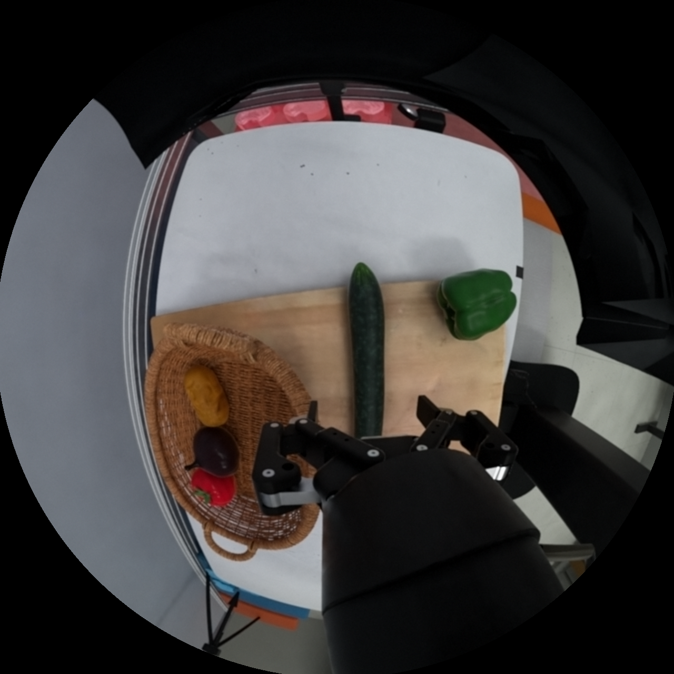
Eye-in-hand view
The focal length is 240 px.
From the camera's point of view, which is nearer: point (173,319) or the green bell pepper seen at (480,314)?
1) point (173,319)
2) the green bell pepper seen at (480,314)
2
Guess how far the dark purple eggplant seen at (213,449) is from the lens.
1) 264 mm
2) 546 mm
1
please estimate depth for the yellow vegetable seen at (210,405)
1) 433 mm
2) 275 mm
2
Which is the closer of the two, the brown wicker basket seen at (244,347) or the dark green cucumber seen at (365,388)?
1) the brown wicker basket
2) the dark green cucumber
1
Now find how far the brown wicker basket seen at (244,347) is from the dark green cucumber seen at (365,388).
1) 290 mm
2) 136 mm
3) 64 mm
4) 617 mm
2
